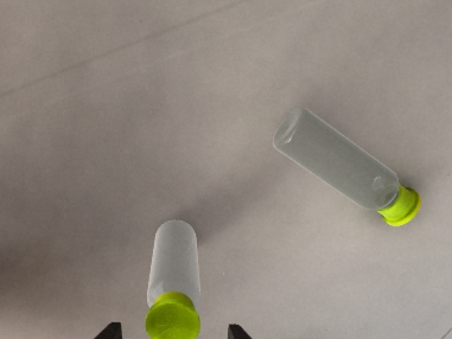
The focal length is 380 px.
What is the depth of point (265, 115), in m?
0.155
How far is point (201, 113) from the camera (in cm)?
15.5
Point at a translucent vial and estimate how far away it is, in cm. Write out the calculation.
Position in the image: (392, 199)
Edge pixels: (282, 122), (404, 210)
Apparent size = √((404 - 282)² + (210 - 122)²) = 150 px
Actual size ≈ 6.1 cm
Depth = focal length × actual size / apparent size = 380 × 6.1 / 150 = 15.5 cm
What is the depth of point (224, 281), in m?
0.185
